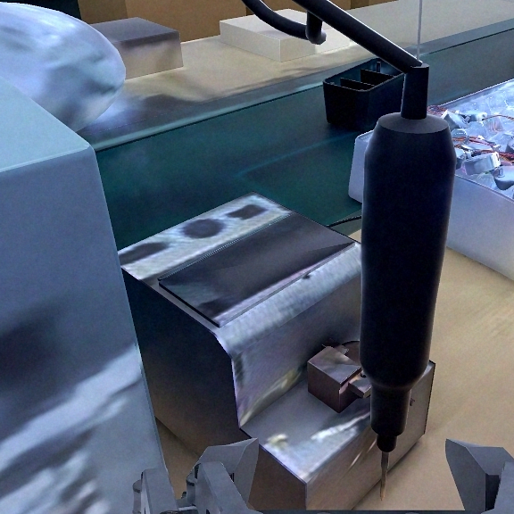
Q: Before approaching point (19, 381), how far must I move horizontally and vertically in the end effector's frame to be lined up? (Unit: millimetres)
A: In the gripper's own frame, pointing the fingers straight at point (19, 381) calls for a shift of 153 millimetres to the left and 13 millimetres up.
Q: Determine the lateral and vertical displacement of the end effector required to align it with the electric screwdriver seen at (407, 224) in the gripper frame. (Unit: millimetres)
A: The alignment correction needed for the electric screwdriver seen at (407, 224) in the gripper's own frame is 27 millimetres to the right and 86 millimetres up.
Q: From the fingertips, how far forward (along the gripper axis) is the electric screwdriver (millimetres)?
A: The approach depth from the fingertips to the electric screwdriver is about 39 millimetres.
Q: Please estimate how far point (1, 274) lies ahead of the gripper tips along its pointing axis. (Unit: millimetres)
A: The axial distance from the jaws to point (1, 274) is 22 millimetres.
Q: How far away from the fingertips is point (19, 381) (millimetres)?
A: The straight-line distance between the gripper tips and point (19, 381) is 162 millimetres.
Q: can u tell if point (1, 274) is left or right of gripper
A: To center on point (1, 274), the arm must translate left.
